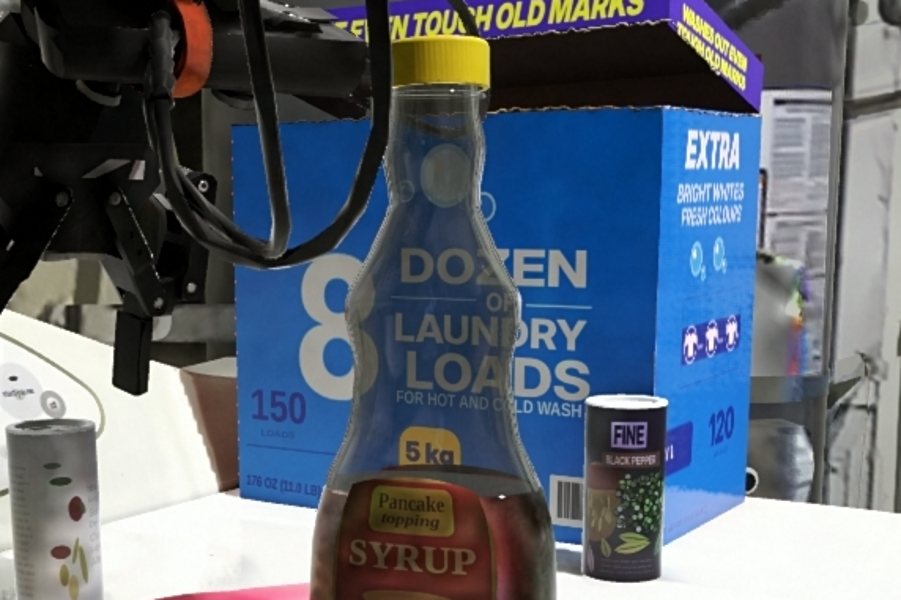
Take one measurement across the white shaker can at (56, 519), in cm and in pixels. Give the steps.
Actual size ≈ 4.0 cm
Edges: (11, 522), (100, 517)
Size in the image = √((100 - 11)² + (522 - 517)²) = 89 px
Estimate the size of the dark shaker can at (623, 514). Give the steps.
Actual size ≈ 9.7 cm
Edges: (622, 582), (626, 395)
Size in the image = √((626 - 622)² + (582 - 395)²) = 187 px
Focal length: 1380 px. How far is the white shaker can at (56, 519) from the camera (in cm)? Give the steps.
Distance = focal length · actual size / size in the image = 1380 · 4.0 / 89 = 62.0 cm
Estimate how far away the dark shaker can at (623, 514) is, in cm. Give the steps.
Distance = focal length · actual size / size in the image = 1380 · 9.7 / 187 = 71.6 cm
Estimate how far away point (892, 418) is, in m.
2.042
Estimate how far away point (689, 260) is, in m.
0.758
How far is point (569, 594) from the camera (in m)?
0.673
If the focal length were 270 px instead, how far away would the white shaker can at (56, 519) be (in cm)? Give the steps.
Distance = focal length · actual size / size in the image = 270 · 4.0 / 89 = 12.1 cm
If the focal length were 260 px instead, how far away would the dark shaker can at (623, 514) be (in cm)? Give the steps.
Distance = focal length · actual size / size in the image = 260 · 9.7 / 187 = 13.5 cm
